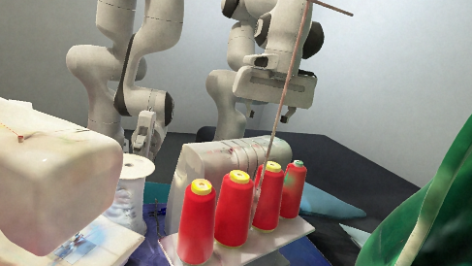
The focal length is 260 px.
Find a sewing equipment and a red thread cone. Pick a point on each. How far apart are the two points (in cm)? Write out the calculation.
Sewing equipment: at (258, 249), depth ≈ 46.0 cm
Red thread cone: at (201, 244), depth ≈ 38.8 cm
Difference across the image ≈ 10.5 cm
Depth difference = 46.0 − 38.8 = 7.2 cm
Total distance = √(difference across the image² + depth difference²) = √(10.5² + 7.2²) = 12.7 cm
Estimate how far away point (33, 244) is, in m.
0.343
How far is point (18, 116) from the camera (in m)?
0.418
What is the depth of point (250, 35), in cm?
102.0
